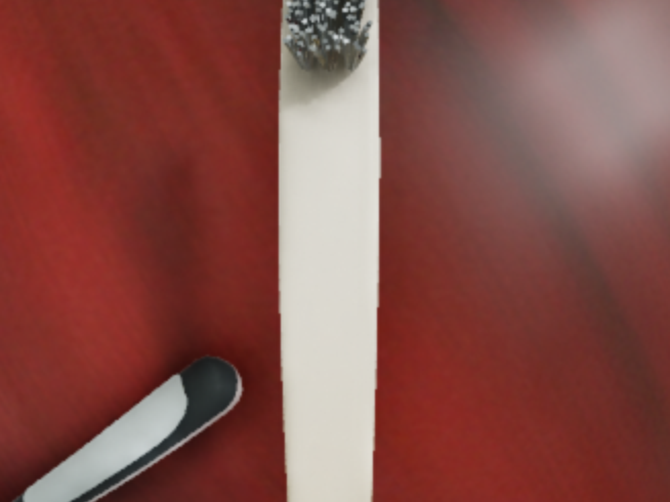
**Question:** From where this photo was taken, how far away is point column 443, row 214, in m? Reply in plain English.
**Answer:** The camera is separated from point column 443, row 214 by 0.117 m.

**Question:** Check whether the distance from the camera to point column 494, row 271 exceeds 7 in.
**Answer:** no

